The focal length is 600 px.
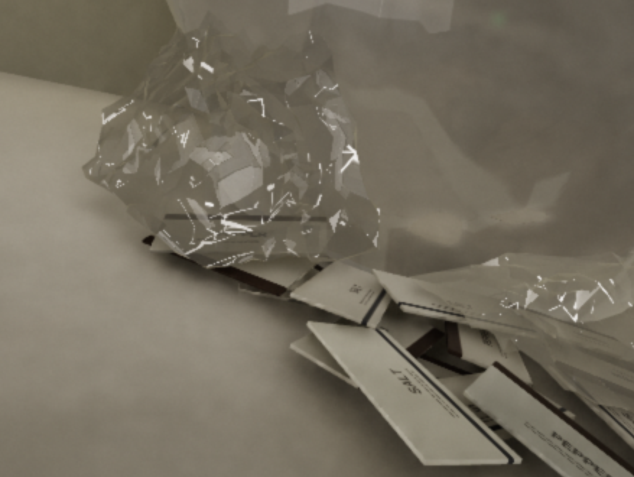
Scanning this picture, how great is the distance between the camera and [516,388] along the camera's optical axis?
0.335 ft

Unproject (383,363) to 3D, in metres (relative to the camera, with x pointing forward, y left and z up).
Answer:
(0.099, -0.011, -0.021)

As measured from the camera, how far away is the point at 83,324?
0.107 m

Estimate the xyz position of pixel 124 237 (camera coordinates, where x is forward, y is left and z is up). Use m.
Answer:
(0.149, 0.047, 0.000)

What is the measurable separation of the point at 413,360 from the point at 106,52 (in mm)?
274

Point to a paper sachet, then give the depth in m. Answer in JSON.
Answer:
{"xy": [419, 390], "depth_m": 0.093}

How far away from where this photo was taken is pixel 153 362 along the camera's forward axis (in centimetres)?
10.1

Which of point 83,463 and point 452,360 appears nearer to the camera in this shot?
point 83,463

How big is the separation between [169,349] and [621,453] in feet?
0.281

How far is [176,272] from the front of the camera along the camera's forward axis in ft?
0.450

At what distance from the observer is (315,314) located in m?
0.134

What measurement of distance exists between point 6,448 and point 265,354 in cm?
4.8

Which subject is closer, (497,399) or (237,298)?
(497,399)

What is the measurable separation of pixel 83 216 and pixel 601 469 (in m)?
0.129

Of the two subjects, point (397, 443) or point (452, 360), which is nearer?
point (397, 443)

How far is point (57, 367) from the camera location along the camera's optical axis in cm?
9.4

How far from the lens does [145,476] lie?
0.076 metres

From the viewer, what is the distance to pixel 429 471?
9.1 cm
